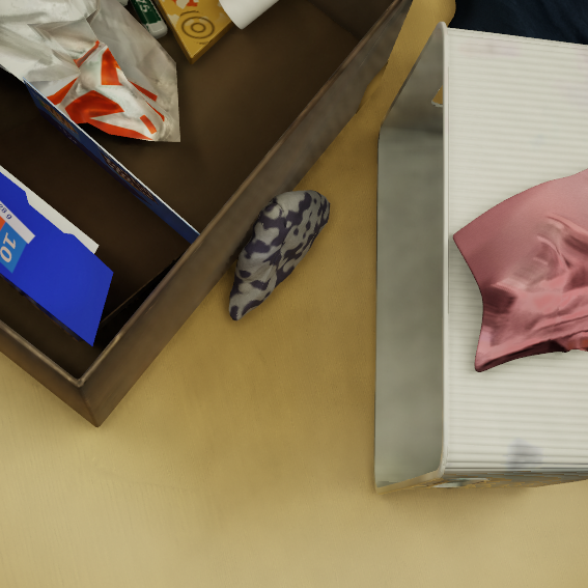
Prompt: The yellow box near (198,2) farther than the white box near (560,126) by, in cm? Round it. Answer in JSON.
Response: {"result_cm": 18}

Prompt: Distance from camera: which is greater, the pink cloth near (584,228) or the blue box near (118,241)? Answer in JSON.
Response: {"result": "blue box"}

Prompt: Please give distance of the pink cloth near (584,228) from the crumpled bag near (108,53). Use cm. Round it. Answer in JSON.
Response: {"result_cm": 46}

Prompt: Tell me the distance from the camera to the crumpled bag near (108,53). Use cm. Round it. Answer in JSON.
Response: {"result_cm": 115}

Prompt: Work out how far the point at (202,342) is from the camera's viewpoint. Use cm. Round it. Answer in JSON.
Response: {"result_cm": 127}

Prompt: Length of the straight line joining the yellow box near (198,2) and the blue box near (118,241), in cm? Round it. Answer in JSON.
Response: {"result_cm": 25}

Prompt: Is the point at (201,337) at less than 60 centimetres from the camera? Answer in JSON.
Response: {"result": false}

